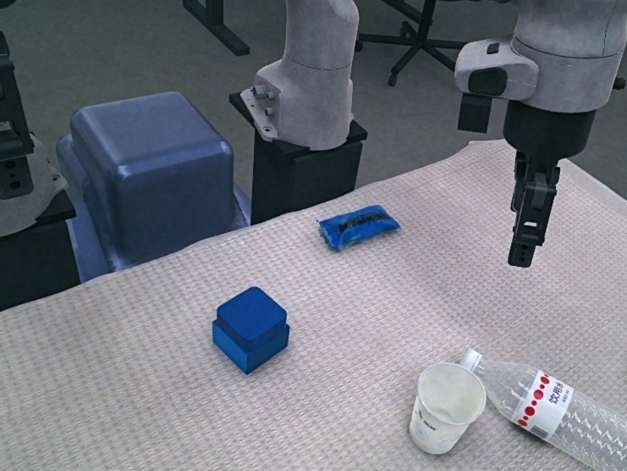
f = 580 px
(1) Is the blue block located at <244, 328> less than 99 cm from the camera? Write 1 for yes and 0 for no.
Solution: 1
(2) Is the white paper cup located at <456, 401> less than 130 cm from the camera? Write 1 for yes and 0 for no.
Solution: 1
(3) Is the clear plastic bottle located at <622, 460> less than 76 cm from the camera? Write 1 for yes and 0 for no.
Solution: 1
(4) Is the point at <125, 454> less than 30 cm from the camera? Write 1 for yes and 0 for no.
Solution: 0
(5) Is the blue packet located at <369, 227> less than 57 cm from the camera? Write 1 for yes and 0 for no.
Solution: 0
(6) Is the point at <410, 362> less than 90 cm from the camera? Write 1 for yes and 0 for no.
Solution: 1
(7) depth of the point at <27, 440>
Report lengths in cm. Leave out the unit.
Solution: 58.1
